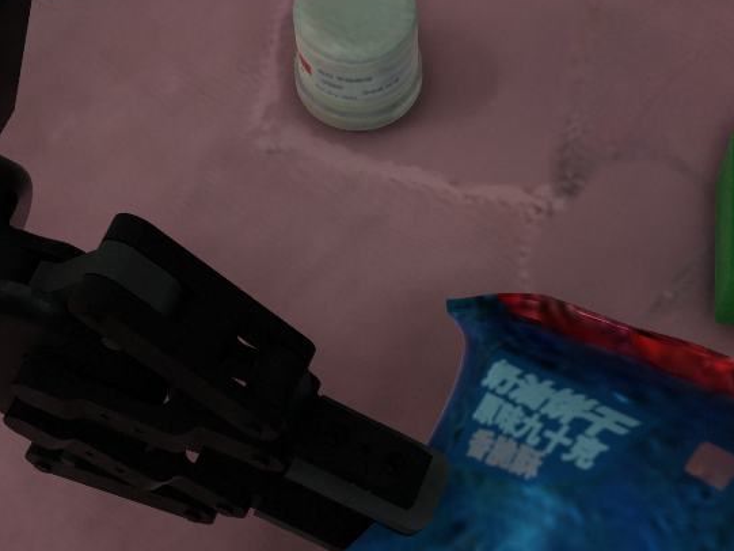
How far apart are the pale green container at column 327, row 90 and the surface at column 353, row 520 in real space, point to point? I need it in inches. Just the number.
10.7
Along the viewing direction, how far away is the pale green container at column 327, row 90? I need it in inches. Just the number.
26.7
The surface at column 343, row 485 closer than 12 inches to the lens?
Nope
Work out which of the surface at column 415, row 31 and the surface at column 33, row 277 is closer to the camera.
surface at column 33, row 277
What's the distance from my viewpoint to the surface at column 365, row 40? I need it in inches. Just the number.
25.9
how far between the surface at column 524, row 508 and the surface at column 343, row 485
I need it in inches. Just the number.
1.8
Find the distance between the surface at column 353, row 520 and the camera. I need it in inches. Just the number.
17.6
